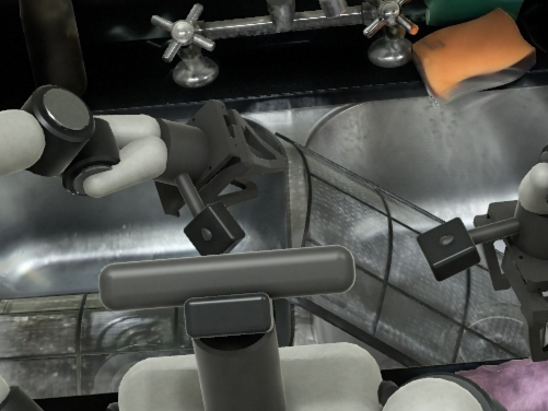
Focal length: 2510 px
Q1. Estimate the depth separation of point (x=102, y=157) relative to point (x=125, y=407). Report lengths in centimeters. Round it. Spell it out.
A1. Thirty-seven centimetres

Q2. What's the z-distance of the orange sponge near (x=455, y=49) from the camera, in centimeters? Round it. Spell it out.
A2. Two hundred fifty-seven centimetres

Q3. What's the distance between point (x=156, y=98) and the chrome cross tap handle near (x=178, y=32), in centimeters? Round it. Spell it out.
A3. Eleven centimetres

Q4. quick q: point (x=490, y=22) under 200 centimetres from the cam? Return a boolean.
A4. False

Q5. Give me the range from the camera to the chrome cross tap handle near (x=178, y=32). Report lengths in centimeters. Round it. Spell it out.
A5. Two hundred fifty centimetres

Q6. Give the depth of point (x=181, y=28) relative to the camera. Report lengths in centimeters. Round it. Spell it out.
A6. Two hundred fifty centimetres

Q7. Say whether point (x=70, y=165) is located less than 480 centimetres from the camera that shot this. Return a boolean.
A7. True

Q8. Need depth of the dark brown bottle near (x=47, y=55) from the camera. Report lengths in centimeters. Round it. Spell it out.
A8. Two hundred fifty-five centimetres

